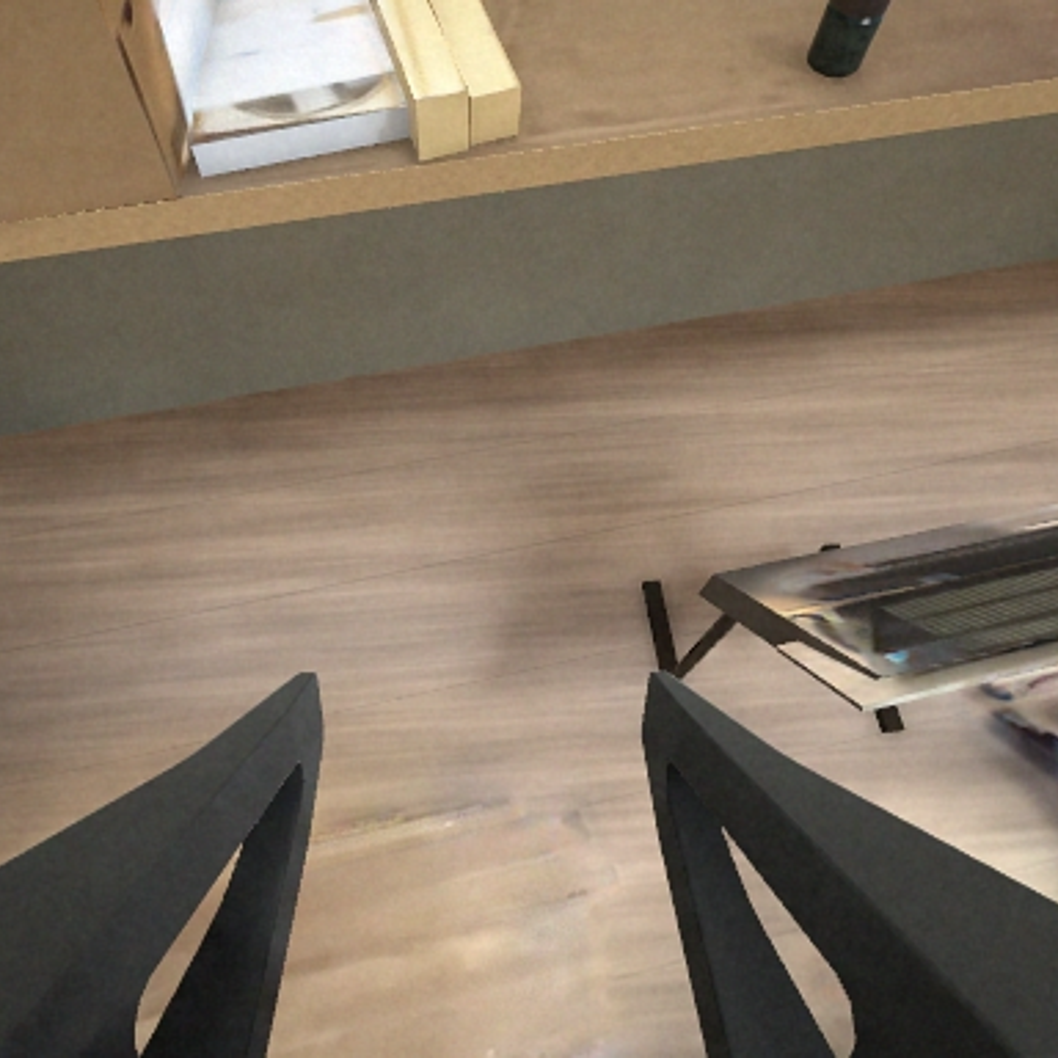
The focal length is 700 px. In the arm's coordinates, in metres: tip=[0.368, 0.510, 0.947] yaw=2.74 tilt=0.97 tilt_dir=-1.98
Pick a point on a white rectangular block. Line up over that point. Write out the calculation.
White rectangular block: at (340, 84)
Where the gripper would land: (469, 872)
Error right in the image: about -0.059 m
Error up in the image: about 0.289 m
Image right, in the arm's axes = (cos(yaw), sin(yaw)) = (cos(2.74), sin(2.74)) = (-0.920, 0.391)
Image up, in the arm's axes = (-sin(yaw), cos(yaw)) = (-0.391, -0.920)
Move = error right * image right + error up * image up = -0.059 * (-0.920, 0.391) + 0.289 * (-0.391, -0.920) = (-0.059, -0.289) m
Goal = tip + move = (0.368, 0.510) + (-0.059, -0.289) = (0.309, 0.221) m
Distance to move = sqrt((-0.059)^2 + (-0.289)^2) = 0.295 m
Lined up to begin with (within 0.02 m)? 0.295 >= 0.02, so no
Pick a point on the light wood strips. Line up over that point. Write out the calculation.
Light wood strips: at (461, 64)
Where the gripper would land: (469, 872)
Error right in the image: about -0.006 m
Error up in the image: about 0.292 m
Image right, in the arm's axes = (cos(yaw), sin(yaw)) = (cos(2.74), sin(2.74)) = (-0.920, 0.391)
Image up, in the arm's axes = (-sin(yaw), cos(yaw)) = (-0.391, -0.920)
Move = error right * image right + error up * image up = -0.006 * (-0.920, 0.391) + 0.292 * (-0.391, -0.920) = (-0.109, -0.271) m
Goal = tip + move = (0.368, 0.510) + (-0.109, -0.271) = (0.259, 0.239) m
Distance to move = sqrt((-0.109)^2 + (-0.271)^2) = 0.292 m
Lined up to begin with (within 0.02 m)? 0.292 >= 0.02, so no
